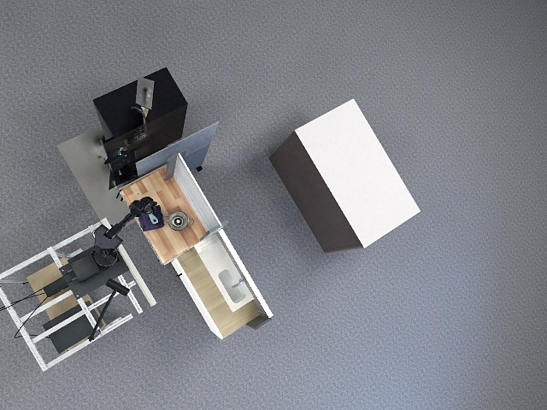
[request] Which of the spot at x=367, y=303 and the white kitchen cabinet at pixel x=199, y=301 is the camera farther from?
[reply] the spot at x=367, y=303
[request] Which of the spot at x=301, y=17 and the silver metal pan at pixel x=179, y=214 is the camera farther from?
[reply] the spot at x=301, y=17
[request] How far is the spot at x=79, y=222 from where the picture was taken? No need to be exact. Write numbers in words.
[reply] nine feet
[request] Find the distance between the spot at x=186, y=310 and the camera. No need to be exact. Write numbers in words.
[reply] nine feet
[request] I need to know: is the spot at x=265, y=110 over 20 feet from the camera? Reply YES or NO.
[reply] NO
